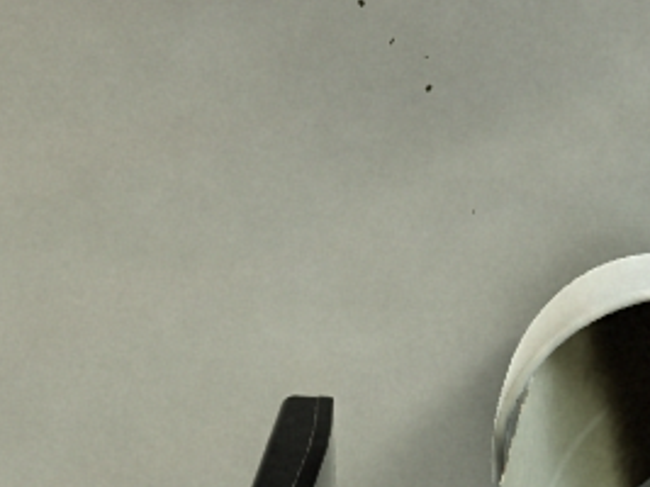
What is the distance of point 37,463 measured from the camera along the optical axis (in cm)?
26.8

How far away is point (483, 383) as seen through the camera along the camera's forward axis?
0.819 ft

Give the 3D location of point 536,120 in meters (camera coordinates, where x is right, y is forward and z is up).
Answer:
(0.040, 0.232, 0.023)

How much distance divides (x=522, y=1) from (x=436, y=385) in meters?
0.079

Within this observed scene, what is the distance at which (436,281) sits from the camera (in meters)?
0.244

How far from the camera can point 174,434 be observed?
0.858 feet

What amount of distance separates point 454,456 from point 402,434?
0.039 ft

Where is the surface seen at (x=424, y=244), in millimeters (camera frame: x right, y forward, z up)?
(20, 242, 0)

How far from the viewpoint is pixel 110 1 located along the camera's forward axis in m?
0.236

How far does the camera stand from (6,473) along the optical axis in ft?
0.883

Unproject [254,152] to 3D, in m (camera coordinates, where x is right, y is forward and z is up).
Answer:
(-0.013, 0.241, 0.017)

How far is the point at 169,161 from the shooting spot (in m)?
0.244

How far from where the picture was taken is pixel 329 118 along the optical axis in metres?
0.237

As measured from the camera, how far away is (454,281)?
0.800 feet
